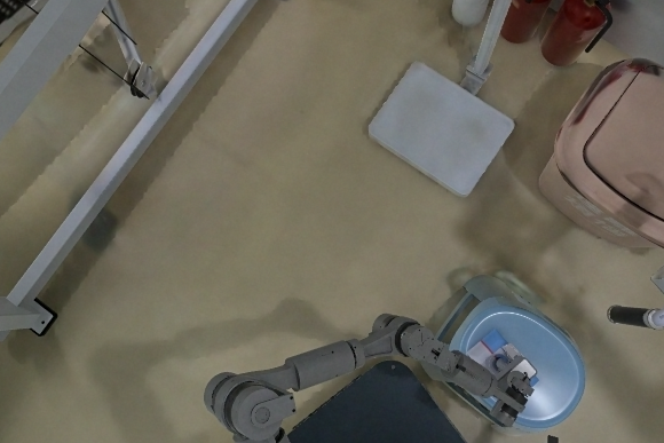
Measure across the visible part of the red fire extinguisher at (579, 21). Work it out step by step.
True size ≈ 15.1 cm
Edge pixels: (557, 13), (605, 32)
Apparent size = √((605 − 557)² + (32 − 13)²) = 52 px
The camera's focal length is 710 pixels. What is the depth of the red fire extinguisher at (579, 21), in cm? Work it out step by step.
Distance = focal length × true size ÷ apparent size = 710 × 15.1 ÷ 52 = 206.2 cm
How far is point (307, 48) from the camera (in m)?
2.511
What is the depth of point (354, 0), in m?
2.535
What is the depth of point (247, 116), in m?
2.477
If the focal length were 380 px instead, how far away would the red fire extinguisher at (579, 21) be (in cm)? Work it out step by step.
Distance = focal length × true size ÷ apparent size = 380 × 15.1 ÷ 52 = 110.3 cm
